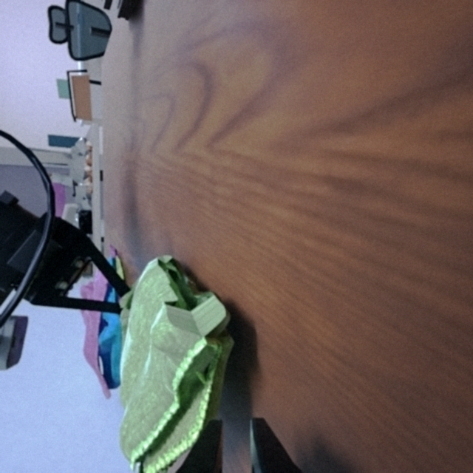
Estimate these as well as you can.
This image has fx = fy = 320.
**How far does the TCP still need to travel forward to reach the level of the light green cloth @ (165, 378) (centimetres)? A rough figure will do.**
The axial distance from the jaws to the light green cloth @ (165, 378) is 5 centimetres.

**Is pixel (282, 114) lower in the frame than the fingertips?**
No.

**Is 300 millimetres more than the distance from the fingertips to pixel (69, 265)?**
Yes

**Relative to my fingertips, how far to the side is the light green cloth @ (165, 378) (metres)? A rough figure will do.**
The side-to-side move that centers the gripper on the light green cloth @ (165, 378) is 0.04 metres to the left.

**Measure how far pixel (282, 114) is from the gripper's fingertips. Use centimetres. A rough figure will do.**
The gap from the gripper tips to pixel (282, 114) is around 14 centimetres.

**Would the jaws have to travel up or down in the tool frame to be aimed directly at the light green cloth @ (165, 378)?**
To aim directly at the light green cloth @ (165, 378), the end effector must shift, in its own frame, down.

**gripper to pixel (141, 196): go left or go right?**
To grasp pixel (141, 196), the jaws have to slide left.

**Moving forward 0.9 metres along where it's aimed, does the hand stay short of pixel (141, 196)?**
No

